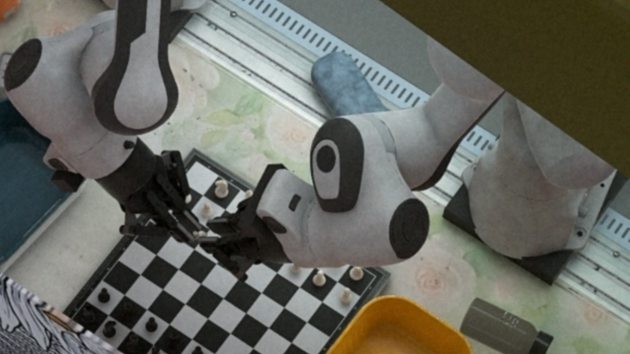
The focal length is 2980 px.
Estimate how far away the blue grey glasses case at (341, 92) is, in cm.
393.1
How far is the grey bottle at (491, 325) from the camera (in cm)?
374.5
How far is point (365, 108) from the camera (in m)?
3.939
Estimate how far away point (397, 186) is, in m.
3.447
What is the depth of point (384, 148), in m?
3.461
